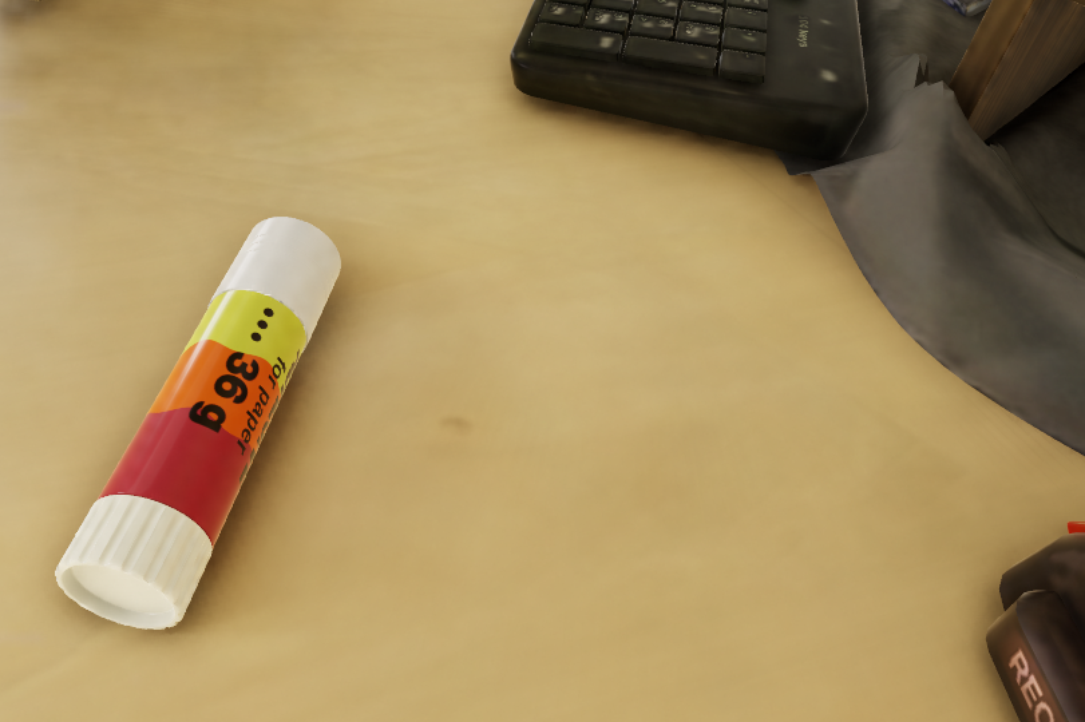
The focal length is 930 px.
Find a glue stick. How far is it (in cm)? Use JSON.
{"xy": [204, 451], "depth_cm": 21.4}
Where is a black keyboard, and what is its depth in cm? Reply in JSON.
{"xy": [689, 30], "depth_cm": 38.1}
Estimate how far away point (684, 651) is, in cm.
21.8
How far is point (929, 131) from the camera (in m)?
0.328
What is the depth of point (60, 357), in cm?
26.3
